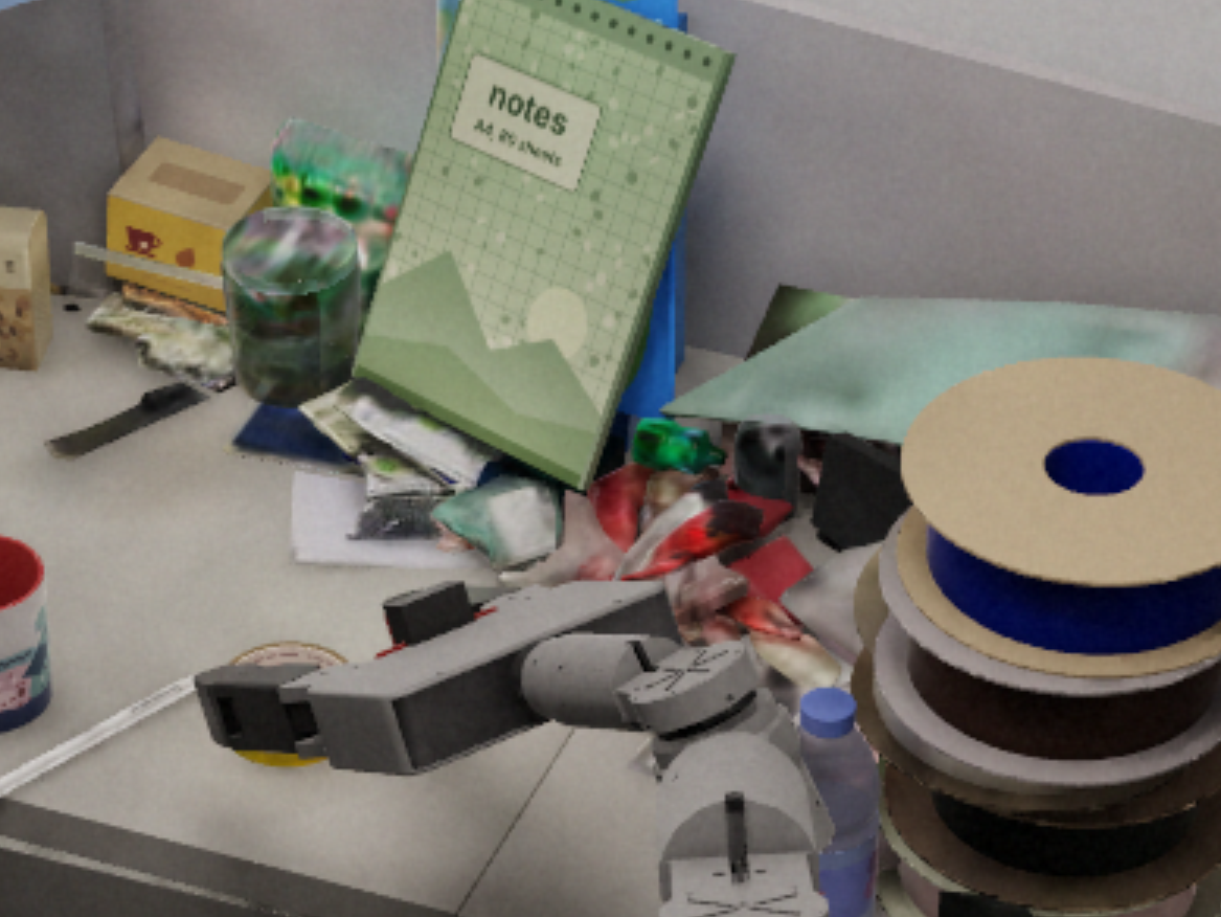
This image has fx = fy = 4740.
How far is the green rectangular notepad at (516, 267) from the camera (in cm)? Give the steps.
Physical size ≈ 29.8 cm
Endpoints: (463, 429), (606, 0)
Apparent size = √((606 − 463)² + (429 − 0)²) = 452 px
Depth = focal length × physical size / apparent size = 4740 × 29.8 / 452 = 312.5 cm
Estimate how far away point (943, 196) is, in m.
3.124
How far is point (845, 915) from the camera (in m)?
2.693
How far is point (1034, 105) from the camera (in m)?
3.062
